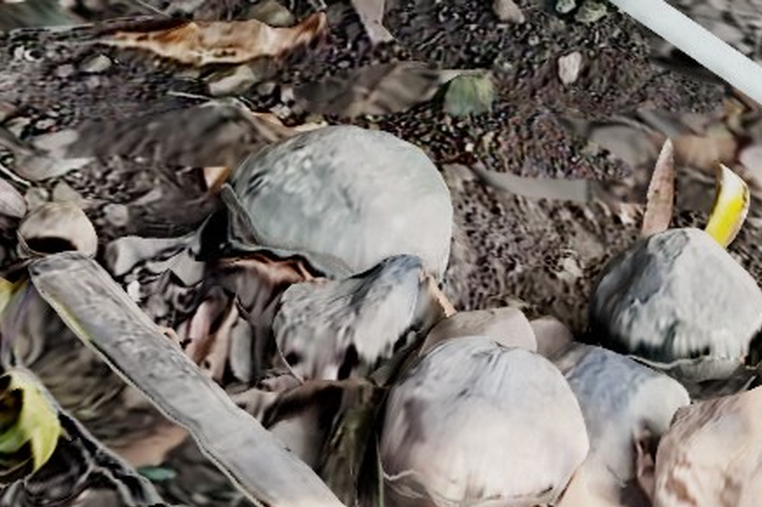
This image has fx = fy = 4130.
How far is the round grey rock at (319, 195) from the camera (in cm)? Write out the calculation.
True size ≈ 18.7 cm
Edge pixels: (221, 183), (451, 211)
Size in the image = sqrt((451 - 221)^2 + (211 - 183)^2) = 232 px
Distance = focal length * true size / size in the image = 4130 * 18.7 / 232 = 332.9 cm
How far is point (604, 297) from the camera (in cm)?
319.2
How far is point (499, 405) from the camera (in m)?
3.004
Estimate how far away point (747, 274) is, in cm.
323.1
